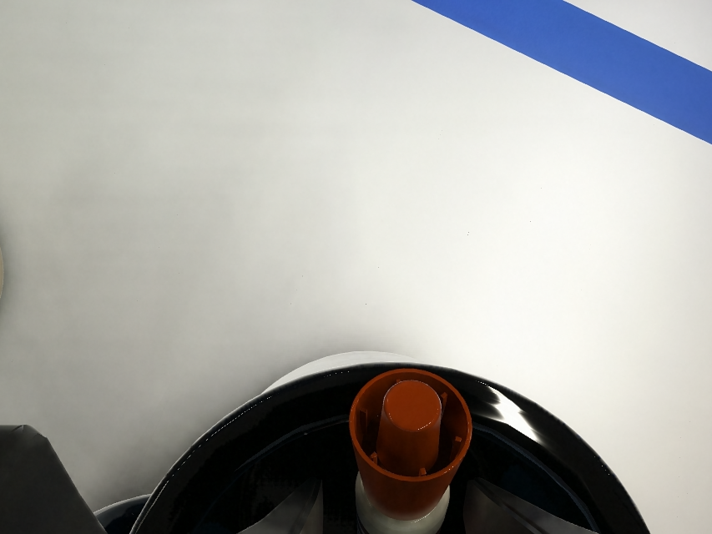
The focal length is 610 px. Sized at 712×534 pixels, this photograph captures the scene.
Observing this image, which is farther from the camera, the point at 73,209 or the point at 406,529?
the point at 73,209

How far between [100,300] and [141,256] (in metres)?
0.020

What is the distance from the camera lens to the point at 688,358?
20.8cm

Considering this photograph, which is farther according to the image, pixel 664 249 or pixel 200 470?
pixel 664 249

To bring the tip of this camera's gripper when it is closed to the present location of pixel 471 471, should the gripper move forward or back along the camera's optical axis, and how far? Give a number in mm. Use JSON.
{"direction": "forward", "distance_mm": 61}

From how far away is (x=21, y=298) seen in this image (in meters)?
0.201

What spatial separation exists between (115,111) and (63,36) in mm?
31

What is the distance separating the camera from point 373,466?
8.9cm

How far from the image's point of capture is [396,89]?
21.0cm

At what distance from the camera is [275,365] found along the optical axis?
0.202 m

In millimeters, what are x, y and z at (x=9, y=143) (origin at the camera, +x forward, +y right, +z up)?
(204, -116, 41)

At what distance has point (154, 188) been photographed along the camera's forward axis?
205mm

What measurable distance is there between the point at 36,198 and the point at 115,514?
0.345 ft

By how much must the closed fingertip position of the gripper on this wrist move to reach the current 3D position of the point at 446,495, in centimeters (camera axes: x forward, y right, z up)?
(-1.6, 0.9, 0.6)

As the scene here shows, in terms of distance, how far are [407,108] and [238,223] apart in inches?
2.75

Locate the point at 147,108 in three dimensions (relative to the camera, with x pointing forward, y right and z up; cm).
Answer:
(20.6, -7.1, 5.4)

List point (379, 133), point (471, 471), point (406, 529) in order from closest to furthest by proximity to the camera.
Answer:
point (406, 529) → point (471, 471) → point (379, 133)

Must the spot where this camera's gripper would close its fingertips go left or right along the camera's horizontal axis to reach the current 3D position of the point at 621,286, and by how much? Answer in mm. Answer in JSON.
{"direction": "right", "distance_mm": 82}

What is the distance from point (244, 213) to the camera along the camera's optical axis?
205 millimetres

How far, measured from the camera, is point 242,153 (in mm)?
206

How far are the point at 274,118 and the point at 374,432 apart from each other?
0.440ft

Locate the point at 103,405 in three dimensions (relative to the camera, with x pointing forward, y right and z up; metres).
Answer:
(0.200, -0.083, -0.045)

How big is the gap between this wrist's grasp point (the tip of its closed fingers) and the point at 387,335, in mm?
81

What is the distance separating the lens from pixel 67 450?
0.198 meters

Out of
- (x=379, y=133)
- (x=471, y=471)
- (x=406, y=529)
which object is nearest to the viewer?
(x=406, y=529)

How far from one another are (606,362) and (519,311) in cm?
3.4

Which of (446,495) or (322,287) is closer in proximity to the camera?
(446,495)
